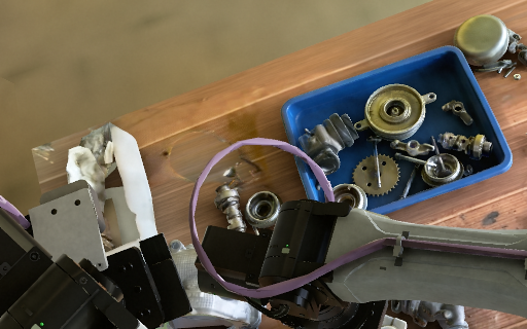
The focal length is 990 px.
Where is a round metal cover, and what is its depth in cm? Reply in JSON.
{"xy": [483, 42], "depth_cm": 123.2}
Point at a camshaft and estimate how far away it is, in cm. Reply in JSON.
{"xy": [470, 146], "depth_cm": 117.9}
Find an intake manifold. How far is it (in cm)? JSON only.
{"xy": [344, 132], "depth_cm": 120.0}
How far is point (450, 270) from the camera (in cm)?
70.1
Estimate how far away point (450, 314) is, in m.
1.071
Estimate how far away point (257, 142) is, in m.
0.865
